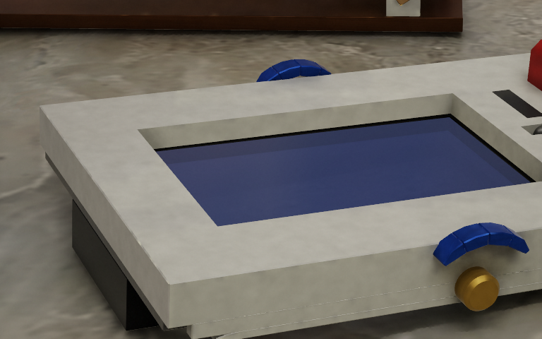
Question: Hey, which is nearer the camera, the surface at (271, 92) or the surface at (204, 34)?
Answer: The surface at (271, 92).

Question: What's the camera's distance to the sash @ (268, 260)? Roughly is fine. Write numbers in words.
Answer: Forty centimetres.

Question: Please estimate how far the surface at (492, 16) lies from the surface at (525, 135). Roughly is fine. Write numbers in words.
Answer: Fifteen centimetres.

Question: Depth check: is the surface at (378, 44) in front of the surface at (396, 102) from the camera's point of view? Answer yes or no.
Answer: No.

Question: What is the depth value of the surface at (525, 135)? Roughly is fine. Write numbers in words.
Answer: Forty-eight centimetres.

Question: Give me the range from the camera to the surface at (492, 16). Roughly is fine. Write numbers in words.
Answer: Sixty-two centimetres.

